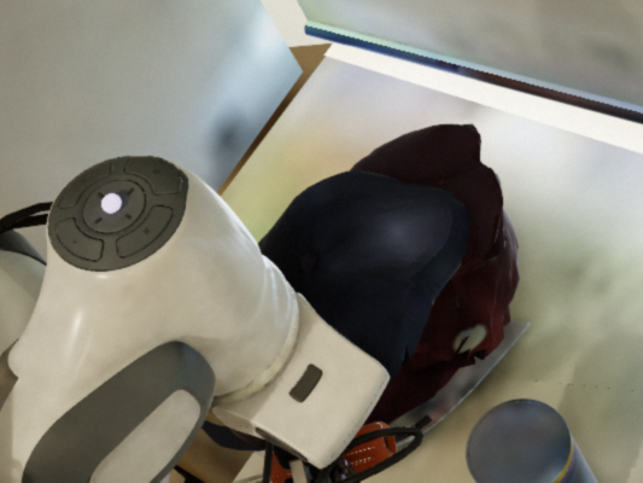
### Is the point at (x=384, y=347) less than 41 centimeters from the camera?
no

### How far does the point at (x=92, y=216) sit from the point at (x=384, y=347)? Use cm. Reply in plain English.
The distance is about 38.7 centimeters.

### depth of the point at (x=203, y=453)
Use cm. Reply in plain English.
The depth is 168.4 centimeters.

### Compute the depth of the point at (x=92, y=216) in camera coordinates. Use cm. Reply in plain English.
Looks like 65.6 centimeters.

### Please determine how far apart the point at (x=88, y=144) and the point at (x=582, y=362) are. Use cm. Reply in plain English.
About 45.3 centimeters apart.

### What's the depth of the point at (x=582, y=362) in this frame? Use cm. Reply in plain English.
Around 109.7 centimeters.

### What depth would a depth sensor at the camera report for the point at (x=639, y=245)? Use cm. Reply in plain English.
Roughly 113.5 centimeters from the viewpoint.

